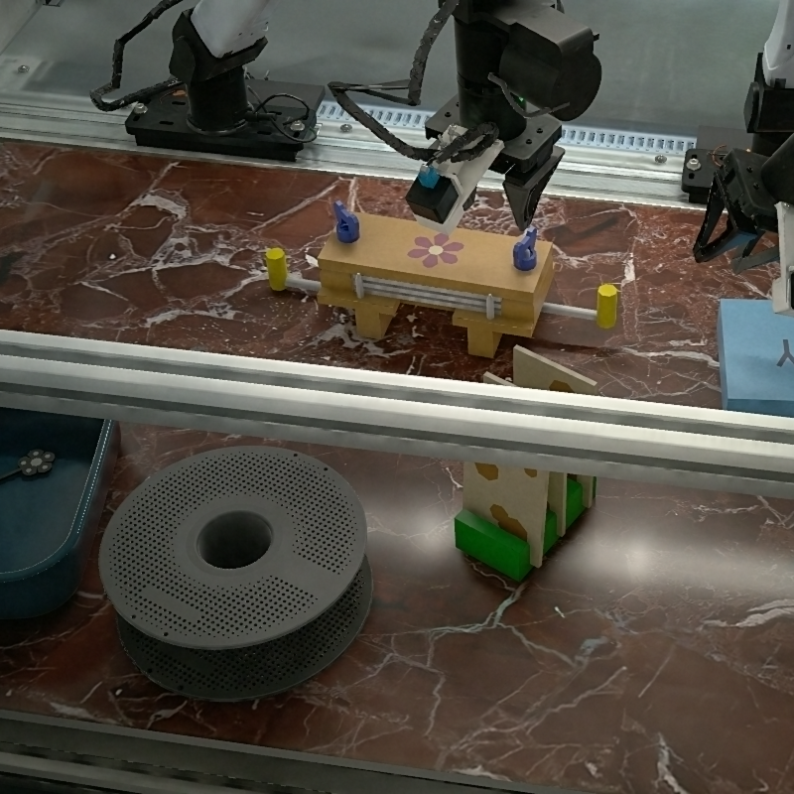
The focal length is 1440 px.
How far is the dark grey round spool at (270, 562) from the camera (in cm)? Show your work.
True span ≈ 19.0 cm
Endpoints: (116, 613), (367, 531)
Span in the image = √((367 - 116)² + (613 - 531)²) = 264 px
Depth = focal length × true span / span in the image = 1440 × 19.0 / 264 = 103.6 cm
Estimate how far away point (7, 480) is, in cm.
121.3
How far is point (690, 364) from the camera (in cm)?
133.7
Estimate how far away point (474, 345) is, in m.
1.330
